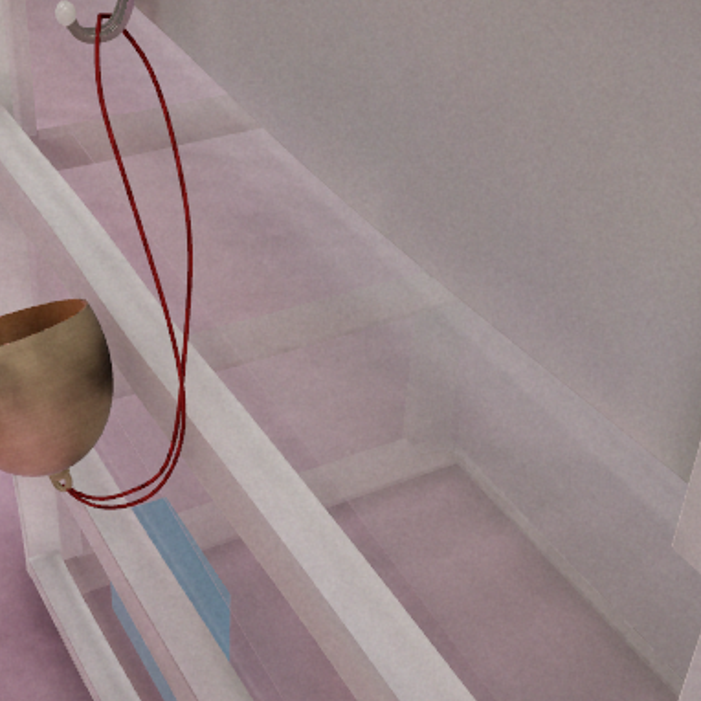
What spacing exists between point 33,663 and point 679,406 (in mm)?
250

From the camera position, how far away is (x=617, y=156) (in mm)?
97

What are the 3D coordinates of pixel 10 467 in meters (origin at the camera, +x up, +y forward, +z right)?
(-0.018, 0.197, -0.052)

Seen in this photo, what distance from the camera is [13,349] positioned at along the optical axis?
0.617 ft

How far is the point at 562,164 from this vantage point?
103 mm

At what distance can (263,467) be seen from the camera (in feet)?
0.589

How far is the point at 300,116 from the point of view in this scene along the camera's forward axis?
0.443 ft

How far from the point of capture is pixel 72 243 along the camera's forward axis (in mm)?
223

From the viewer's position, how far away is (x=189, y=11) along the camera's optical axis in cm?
15.5

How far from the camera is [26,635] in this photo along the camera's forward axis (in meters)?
0.322

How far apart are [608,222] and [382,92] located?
3.0cm

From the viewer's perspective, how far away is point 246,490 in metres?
0.175

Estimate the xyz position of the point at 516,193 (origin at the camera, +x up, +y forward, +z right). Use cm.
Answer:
(1.3, 10.8, 1.4)

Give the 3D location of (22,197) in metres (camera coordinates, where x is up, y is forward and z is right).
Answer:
(0.028, 0.238, -0.060)
